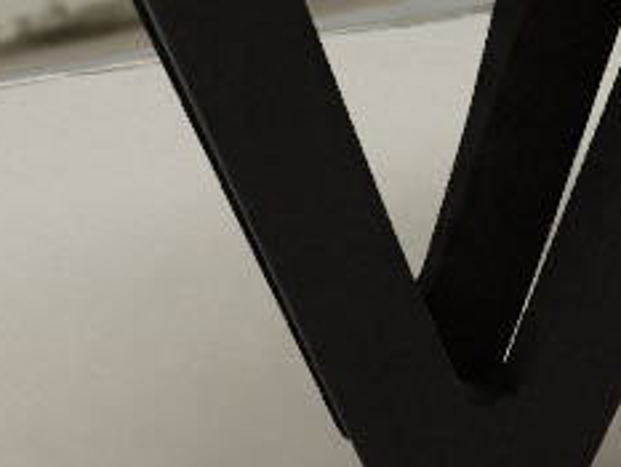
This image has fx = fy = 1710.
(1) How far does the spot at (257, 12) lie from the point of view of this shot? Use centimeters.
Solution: 12.1 cm.
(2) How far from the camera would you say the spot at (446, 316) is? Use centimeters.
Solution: 17.3 cm.
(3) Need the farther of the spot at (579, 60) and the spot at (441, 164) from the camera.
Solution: The spot at (441, 164).
